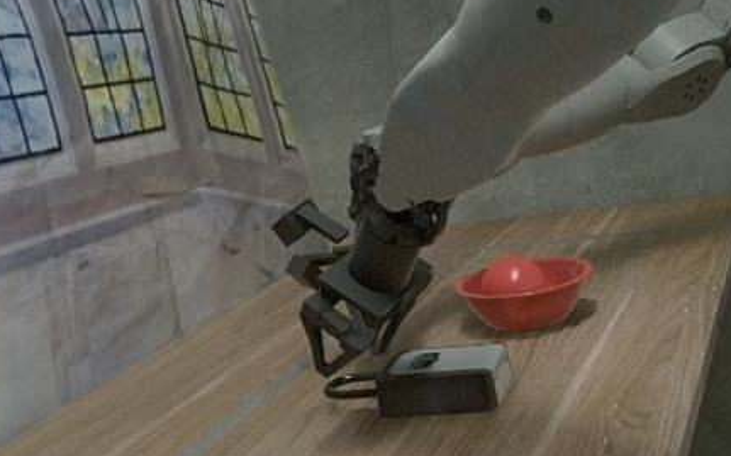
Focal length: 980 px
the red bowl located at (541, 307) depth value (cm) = 109
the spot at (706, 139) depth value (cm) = 164
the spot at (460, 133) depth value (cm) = 67
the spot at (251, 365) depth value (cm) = 121
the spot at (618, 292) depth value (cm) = 121
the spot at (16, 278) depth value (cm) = 112
